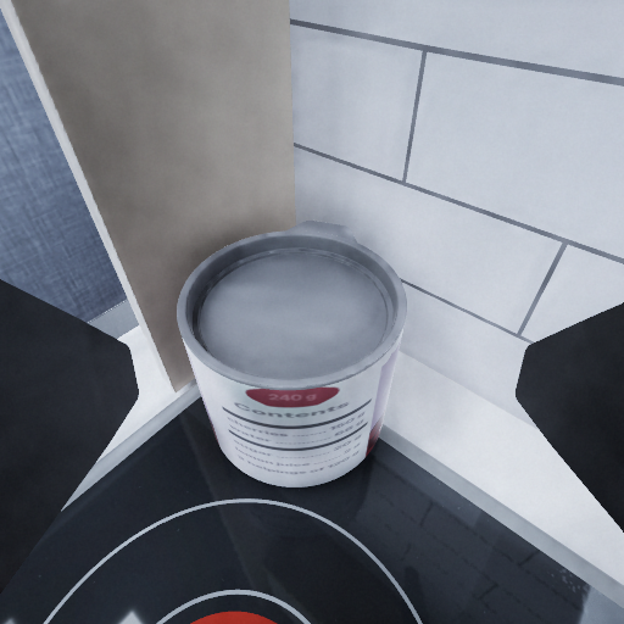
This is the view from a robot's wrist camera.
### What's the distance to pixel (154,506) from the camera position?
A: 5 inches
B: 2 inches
A

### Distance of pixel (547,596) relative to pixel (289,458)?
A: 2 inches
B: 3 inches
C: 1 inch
B

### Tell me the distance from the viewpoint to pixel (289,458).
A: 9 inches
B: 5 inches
B

